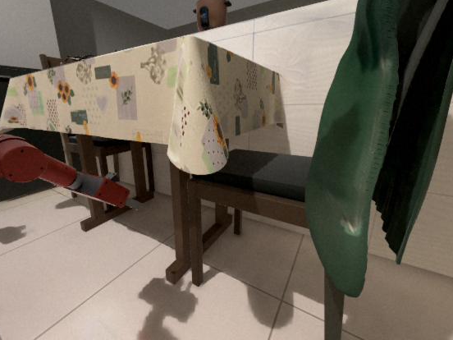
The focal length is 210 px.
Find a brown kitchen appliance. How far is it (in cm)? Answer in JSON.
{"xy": [215, 11], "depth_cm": 103.7}
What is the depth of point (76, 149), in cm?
131.4
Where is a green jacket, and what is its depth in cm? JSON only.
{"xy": [398, 144], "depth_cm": 50.7}
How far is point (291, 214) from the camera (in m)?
0.49
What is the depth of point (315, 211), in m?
0.37
